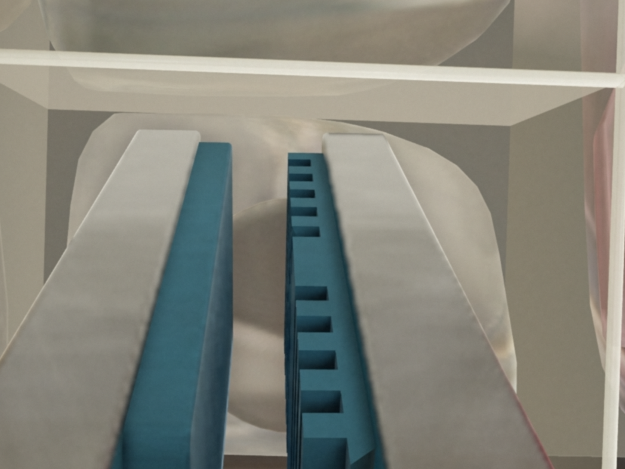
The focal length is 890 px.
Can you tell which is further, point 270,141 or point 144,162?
point 270,141

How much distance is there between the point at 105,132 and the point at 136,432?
6.0 cm

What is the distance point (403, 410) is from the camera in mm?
41

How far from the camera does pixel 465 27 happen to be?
0.087m

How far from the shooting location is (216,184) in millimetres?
71

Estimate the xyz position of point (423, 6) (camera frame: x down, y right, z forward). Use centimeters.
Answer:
(-2.1, 1.0, 8.4)

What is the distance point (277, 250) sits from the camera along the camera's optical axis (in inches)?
3.53

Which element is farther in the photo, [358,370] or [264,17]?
[264,17]

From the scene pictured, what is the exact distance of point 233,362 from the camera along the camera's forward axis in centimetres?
9.0

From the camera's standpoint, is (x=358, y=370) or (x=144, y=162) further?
(x=144, y=162)

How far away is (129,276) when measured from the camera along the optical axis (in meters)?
0.053

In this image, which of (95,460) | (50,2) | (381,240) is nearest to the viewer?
(95,460)

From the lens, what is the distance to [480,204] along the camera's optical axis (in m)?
0.097

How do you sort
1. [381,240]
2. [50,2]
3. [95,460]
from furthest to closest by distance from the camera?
1. [50,2]
2. [381,240]
3. [95,460]

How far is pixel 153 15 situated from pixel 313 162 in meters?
0.020

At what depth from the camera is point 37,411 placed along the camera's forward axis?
0.040m

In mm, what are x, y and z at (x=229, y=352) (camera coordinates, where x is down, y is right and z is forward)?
(11, -8, 81)

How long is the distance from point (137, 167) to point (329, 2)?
0.025m

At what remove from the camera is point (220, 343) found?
6.5 centimetres

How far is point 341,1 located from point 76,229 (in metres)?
0.037

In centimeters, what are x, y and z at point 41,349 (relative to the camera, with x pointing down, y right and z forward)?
(0.6, -1.4, 4.5)
